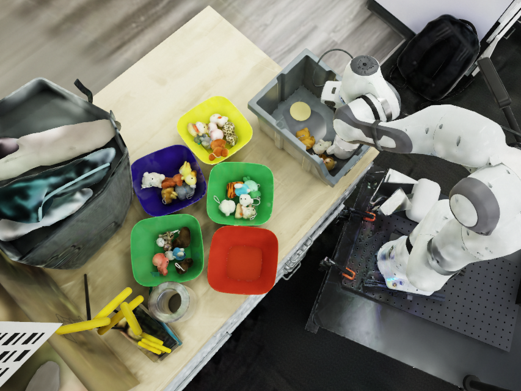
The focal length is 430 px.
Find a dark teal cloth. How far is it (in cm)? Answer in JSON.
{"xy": [47, 184], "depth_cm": 97.6}
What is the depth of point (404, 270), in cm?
129.3
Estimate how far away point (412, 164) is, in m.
2.452
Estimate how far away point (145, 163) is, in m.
1.302
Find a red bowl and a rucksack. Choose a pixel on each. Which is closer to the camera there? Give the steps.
Red bowl: pixel (240, 256), depth ≈ 131.5 cm
Rucksack: pixel (418, 65), depth ≈ 242.6 cm
Compare the depths: 131.5 < 242.6
Closer to the camera: red bowl
